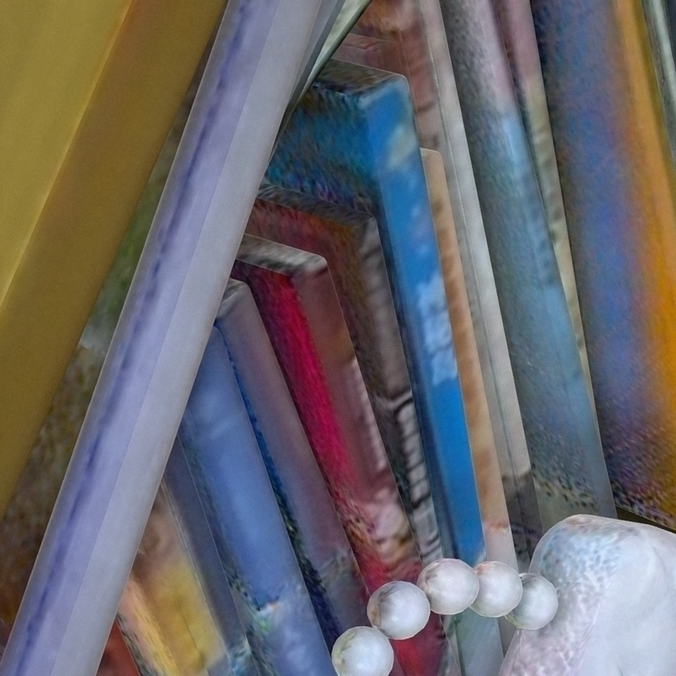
The range from the camera to the spot at pixel (x=241, y=624) is 443 mm.
The camera sees the spot at pixel (x=359, y=549) at a depth of 457 mm.
From the viewpoint of this photo, the spot at pixel (x=534, y=654) is 448 mm away.
In this image, the depth of the spot at pixel (x=188, y=447) is roughly 429 mm.
The camera is separated from the spot at pixel (x=233, y=360) by 423 mm.
